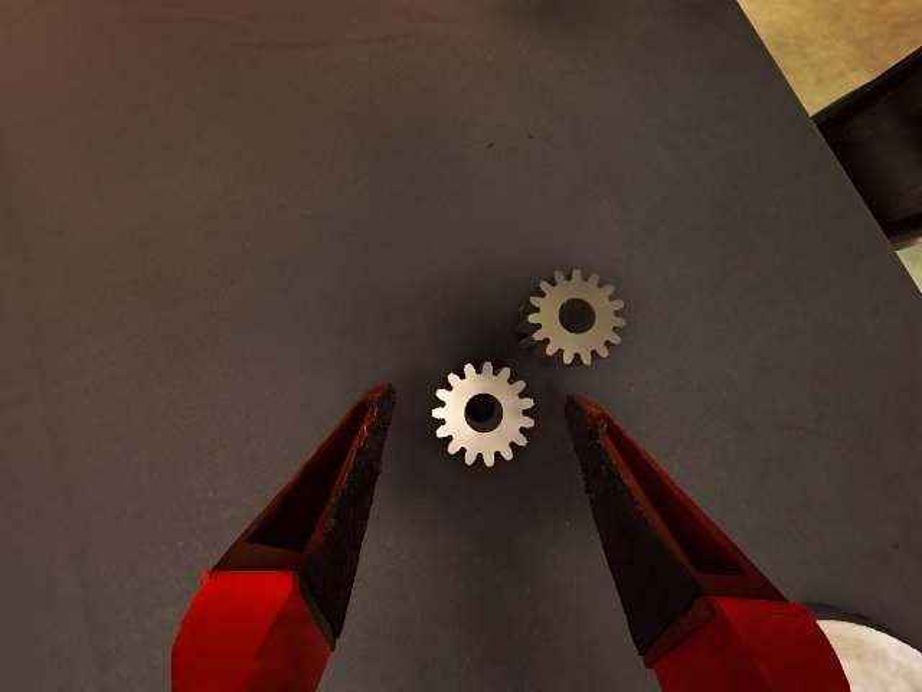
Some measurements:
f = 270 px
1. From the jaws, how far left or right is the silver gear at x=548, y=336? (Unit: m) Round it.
Right 0.03 meters
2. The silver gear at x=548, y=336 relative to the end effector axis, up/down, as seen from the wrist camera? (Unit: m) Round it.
Up 0.02 meters
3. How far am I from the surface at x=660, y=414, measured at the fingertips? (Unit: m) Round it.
0.10 meters
